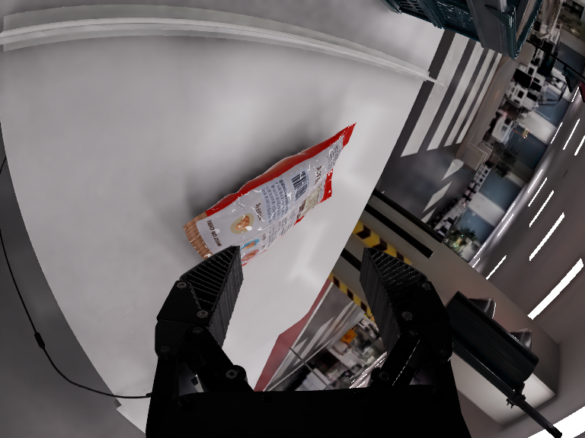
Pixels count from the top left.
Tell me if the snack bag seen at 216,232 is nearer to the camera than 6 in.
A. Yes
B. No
B. No
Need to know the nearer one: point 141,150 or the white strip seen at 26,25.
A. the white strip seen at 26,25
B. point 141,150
A. the white strip seen at 26,25
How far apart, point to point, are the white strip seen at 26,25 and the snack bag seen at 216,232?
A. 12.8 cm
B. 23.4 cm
B. 23.4 cm
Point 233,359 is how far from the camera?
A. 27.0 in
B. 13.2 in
A. 27.0 in
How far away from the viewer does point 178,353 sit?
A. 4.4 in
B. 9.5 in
A. 4.4 in
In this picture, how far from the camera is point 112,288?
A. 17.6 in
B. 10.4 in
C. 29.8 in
B. 10.4 in
